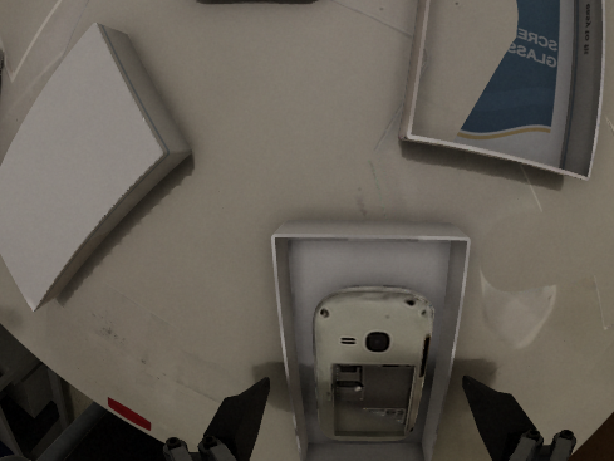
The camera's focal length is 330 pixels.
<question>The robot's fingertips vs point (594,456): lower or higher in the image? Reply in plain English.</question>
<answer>In the image, the robot's fingertips appear higher than point (594,456).</answer>
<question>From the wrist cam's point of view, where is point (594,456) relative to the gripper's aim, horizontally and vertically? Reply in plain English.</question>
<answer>The in-plane displacement between the gripper axis and point (594,456) amounts to 332 millimetres to the right and 234 millimetres down.</answer>
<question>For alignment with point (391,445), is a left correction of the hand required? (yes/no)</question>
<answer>No.</answer>
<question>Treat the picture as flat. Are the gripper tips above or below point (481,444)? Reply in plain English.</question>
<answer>The gripper tips appear above point (481,444) in the picture.</answer>
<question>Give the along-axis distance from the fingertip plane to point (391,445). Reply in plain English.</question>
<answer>The remaining forward travel before the fingers are even with point (391,445) is 25 millimetres.</answer>
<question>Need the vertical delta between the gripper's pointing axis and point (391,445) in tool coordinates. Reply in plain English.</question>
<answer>Viewed through the wrist-mounted camera, point (391,445) is displaced vertically from the gripper's boresight by 73 millimetres down.</answer>
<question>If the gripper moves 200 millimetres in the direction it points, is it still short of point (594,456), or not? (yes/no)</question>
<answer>No.</answer>
